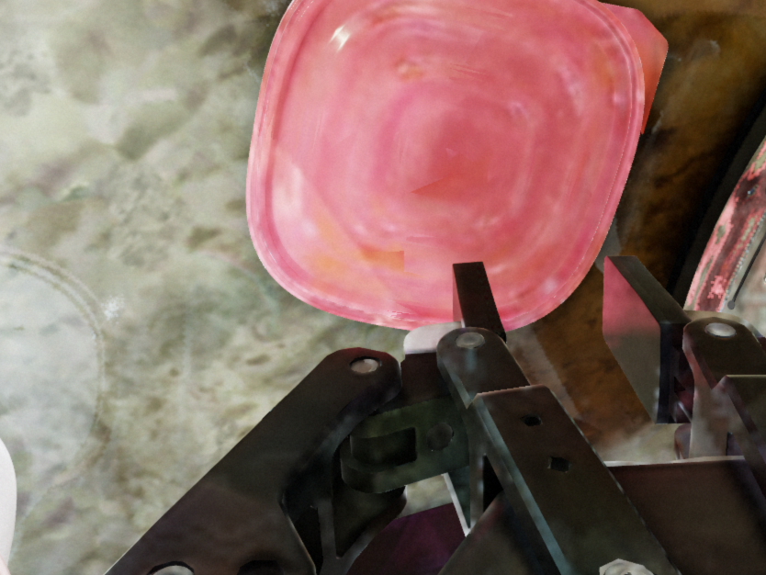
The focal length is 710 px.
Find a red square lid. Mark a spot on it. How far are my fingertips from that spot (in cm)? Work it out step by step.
Where the fingertips would meet: pixel (541, 296), depth ≈ 16.9 cm
Red square lid: pixel (356, 167), depth ≈ 28.7 cm
Ahead = object depth - fingertip depth = 28.7 - 16.9 = 11.8 cm
Right of the fingertips ≈ -5.1 cm
Down from the fingertips ≈ -3.6 cm
Straight-line distance = √(ahead² + right² + down²) = √(11.8² + (-5.1)² + (-3.6)²) = 13.3 cm
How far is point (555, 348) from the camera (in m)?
0.34
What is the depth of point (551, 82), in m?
0.29
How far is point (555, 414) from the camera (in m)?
0.09
